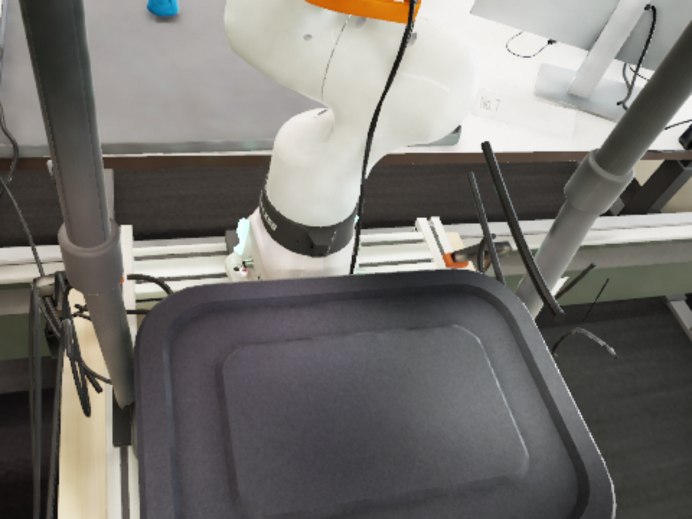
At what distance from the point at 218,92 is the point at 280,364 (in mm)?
703

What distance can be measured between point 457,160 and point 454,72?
2.098 ft

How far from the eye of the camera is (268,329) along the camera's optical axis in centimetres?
55.4

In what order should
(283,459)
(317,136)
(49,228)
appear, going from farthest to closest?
1. (49,228)
2. (317,136)
3. (283,459)

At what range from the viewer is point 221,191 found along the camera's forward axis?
194.5cm

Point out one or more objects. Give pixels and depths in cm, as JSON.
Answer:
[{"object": "black cables", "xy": [81, 395], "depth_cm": 61.6}]

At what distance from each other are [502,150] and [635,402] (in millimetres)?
1040

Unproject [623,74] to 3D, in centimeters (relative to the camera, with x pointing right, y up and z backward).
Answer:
(63.2, 42.3, -142.4)

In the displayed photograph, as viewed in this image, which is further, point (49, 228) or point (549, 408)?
point (49, 228)

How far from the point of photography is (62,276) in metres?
0.723

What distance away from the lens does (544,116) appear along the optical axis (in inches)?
48.82

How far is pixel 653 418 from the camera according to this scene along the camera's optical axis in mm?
1788

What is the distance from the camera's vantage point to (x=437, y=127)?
1.814 feet

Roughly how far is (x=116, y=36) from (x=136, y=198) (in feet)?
2.603

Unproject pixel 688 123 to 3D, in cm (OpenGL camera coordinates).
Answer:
(75.1, 30.0, -138.0)

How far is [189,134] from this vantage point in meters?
1.003

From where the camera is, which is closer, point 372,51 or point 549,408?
point 372,51

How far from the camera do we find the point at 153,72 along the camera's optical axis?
1079mm
